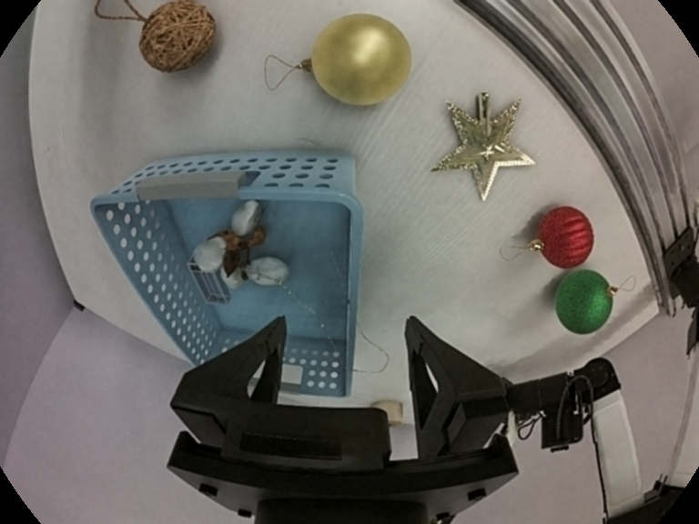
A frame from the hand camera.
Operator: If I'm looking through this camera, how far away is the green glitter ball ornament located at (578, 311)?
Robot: 22.8 cm
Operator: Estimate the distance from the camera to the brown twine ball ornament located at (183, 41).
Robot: 10.9 cm
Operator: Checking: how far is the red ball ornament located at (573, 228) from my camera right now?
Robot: 18.0 cm
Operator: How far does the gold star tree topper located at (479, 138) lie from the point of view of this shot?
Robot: 17.9 cm
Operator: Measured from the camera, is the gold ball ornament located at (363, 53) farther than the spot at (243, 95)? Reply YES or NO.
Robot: NO
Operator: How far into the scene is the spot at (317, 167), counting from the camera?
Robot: 17.3 cm
